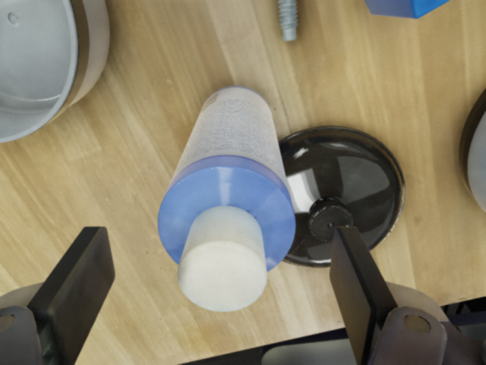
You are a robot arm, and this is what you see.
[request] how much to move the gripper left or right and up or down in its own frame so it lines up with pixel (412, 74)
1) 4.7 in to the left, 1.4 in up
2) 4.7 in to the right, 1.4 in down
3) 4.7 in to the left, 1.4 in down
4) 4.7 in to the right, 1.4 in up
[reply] 4)
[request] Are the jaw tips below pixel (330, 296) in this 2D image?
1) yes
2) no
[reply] 2)
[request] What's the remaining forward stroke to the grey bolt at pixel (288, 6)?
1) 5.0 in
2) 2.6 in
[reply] 1)
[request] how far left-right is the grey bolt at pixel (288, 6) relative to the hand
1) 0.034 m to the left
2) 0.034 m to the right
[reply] 2)
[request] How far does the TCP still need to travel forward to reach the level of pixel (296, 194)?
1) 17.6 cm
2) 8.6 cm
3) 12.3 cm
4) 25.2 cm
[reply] 3)
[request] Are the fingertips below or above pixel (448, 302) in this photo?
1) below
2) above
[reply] 2)
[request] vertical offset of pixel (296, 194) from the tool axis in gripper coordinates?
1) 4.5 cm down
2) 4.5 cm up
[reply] 1)
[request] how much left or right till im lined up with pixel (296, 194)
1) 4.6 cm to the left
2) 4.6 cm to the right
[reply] 2)
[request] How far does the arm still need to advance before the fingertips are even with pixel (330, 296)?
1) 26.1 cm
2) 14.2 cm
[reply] 2)
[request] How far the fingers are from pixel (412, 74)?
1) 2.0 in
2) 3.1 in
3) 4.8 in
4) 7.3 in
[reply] 4)
